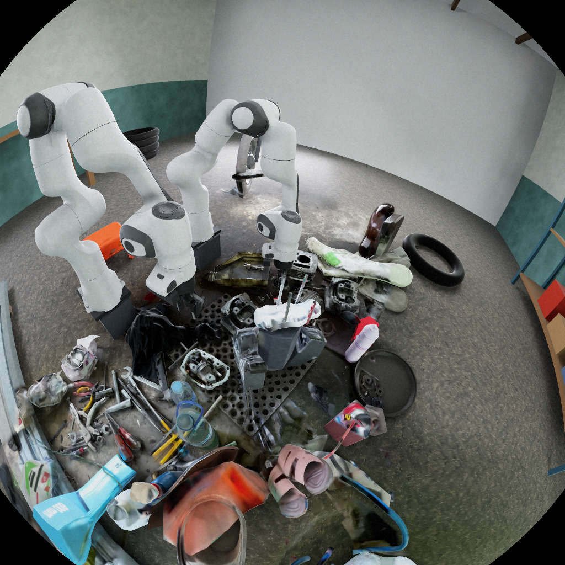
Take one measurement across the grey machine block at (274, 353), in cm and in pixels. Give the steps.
True size ≈ 26.6 cm
Edge pixels: (235, 361), (325, 344)
Size in pixels = √((325 − 235)² + (361 − 344)²) = 92 px
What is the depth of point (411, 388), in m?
0.782
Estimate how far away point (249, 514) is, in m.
0.446
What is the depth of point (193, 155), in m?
0.743
